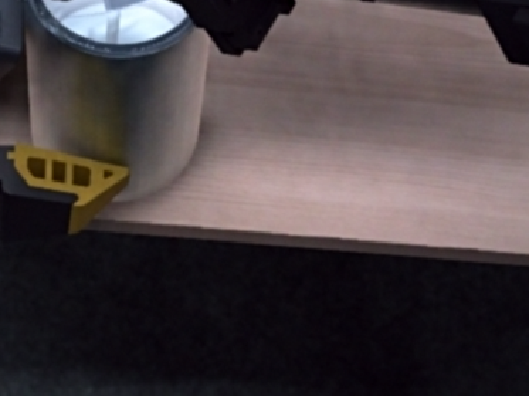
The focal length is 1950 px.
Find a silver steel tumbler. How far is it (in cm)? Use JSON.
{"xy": [148, 92], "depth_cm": 88.1}
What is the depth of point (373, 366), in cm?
164.3
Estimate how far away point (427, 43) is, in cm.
103.8
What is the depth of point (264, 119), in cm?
101.3
